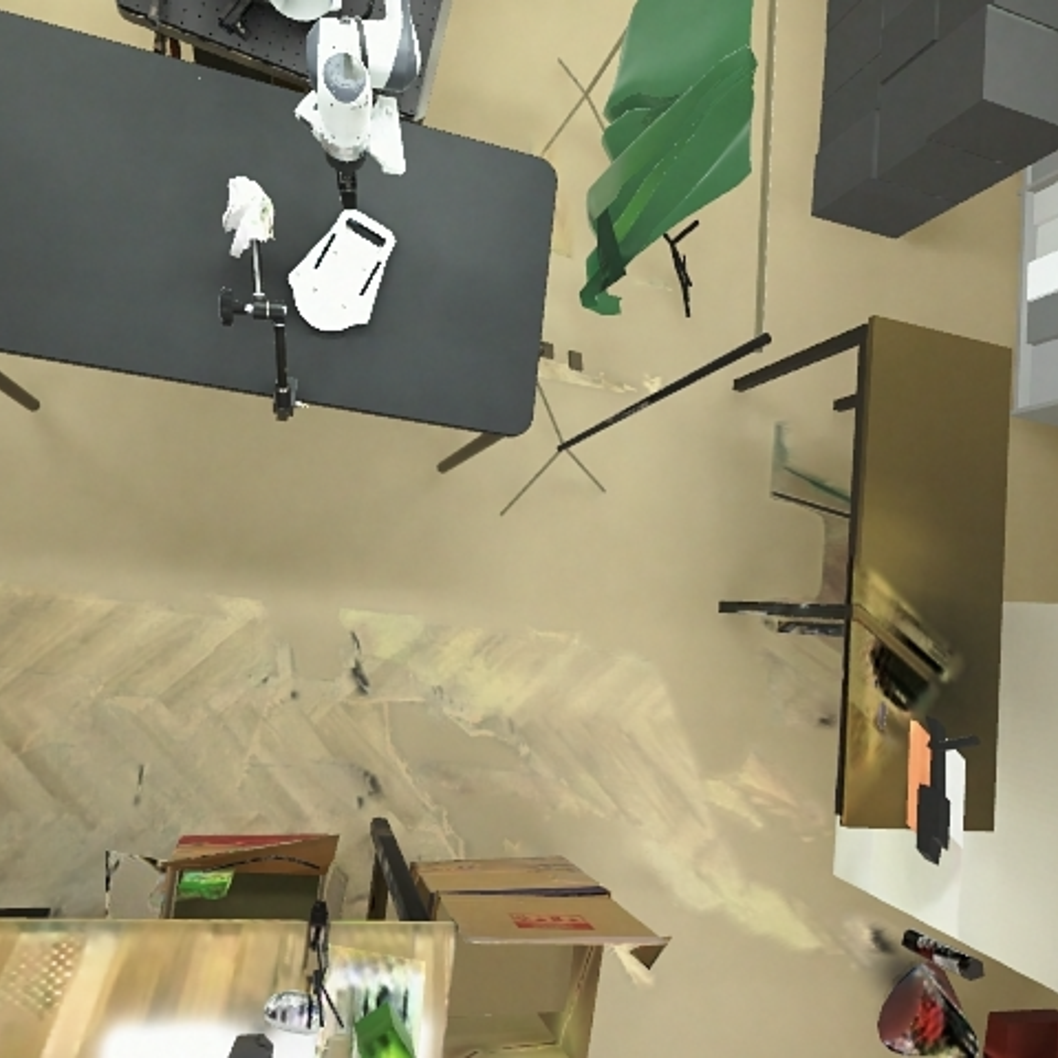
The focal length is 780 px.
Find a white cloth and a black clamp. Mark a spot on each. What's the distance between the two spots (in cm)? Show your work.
White cloth: pixel (258, 219), depth ≈ 147.5 cm
Black clamp: pixel (285, 402), depth ≈ 160.4 cm
Gap in the image plane ≈ 32.6 cm
Depth gap = 160.4 − 147.5 = 12.9 cm
Straight-line distance = √(gap in the image plane² + depth gap²) = √(32.6² + 12.9²) = 35.1 cm
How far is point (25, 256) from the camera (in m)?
1.560
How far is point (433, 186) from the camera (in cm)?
180.8
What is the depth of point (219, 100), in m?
1.686
